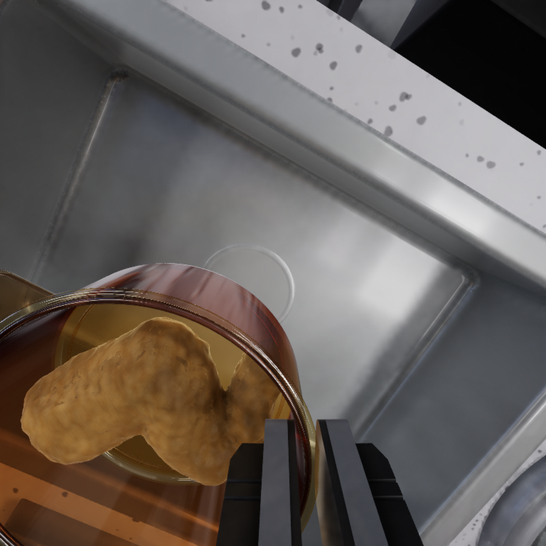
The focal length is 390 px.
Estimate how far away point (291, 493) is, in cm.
6.8
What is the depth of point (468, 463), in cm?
16.8
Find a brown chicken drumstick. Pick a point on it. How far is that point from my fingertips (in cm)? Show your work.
Where the fingertips would meet: at (307, 474), depth ≈ 8.7 cm
Brown chicken drumstick: at (149, 376), depth ≈ 9.8 cm
Ahead = object depth - fingertip depth = 9.8 - 8.7 = 1.1 cm
Right of the fingertips ≈ -3.8 cm
Down from the fingertips ≈ -1.9 cm
Distance = sqrt(ahead^2 + right^2 + down^2) = sqrt(1.1^2 + (-3.8)^2 + (-1.9)^2) = 4.4 cm
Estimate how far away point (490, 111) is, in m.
0.392
